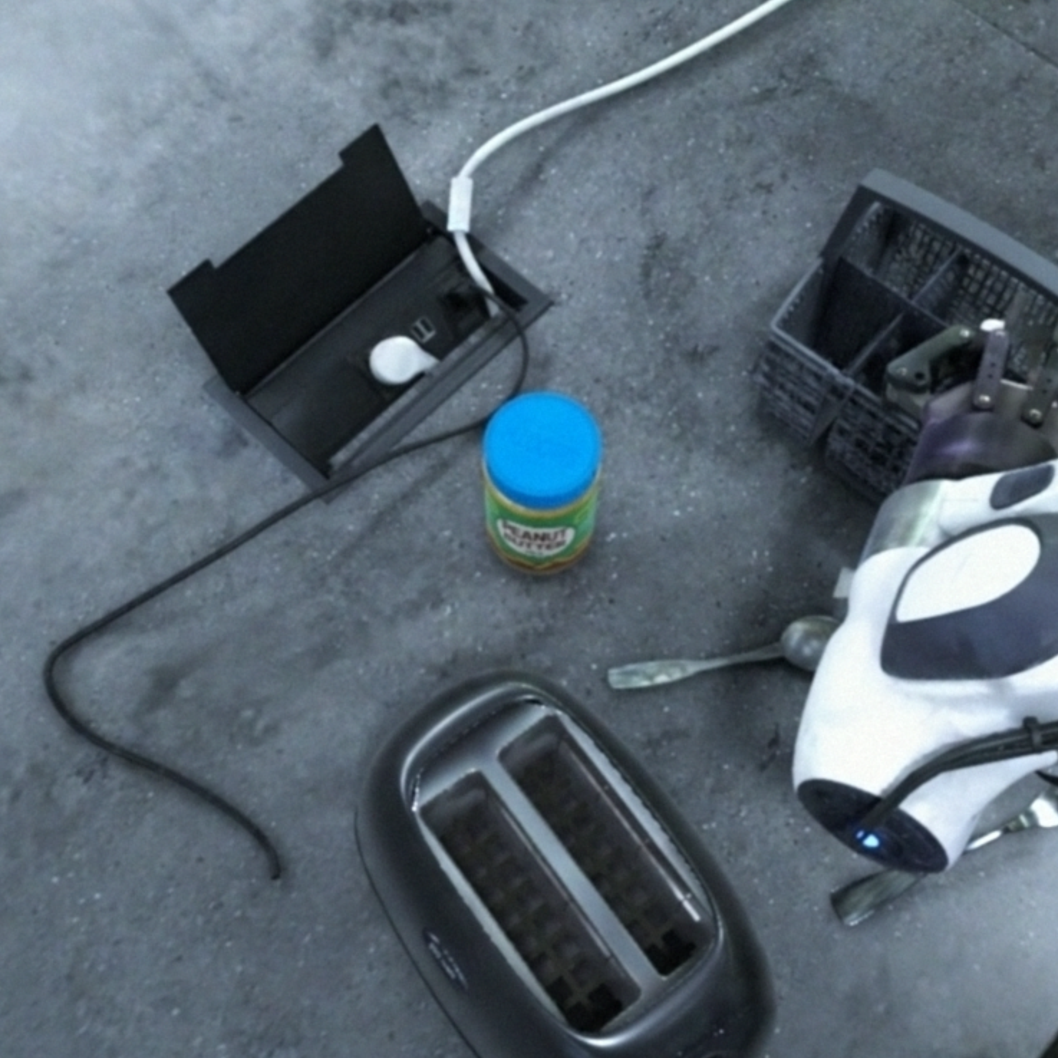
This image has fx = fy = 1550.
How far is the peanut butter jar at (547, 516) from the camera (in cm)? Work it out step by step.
Real span ≈ 7.0 cm
Edge pixels: (486, 516), (593, 517)
Span in pixels = √((593 − 486)² + (517 − 516)²) = 107 px
Depth = focal length × real span ÷ span in pixels = 1550 × 7.0 ÷ 107 = 101.4 cm
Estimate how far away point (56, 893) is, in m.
0.96
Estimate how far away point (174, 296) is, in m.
1.07
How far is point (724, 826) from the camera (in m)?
0.97
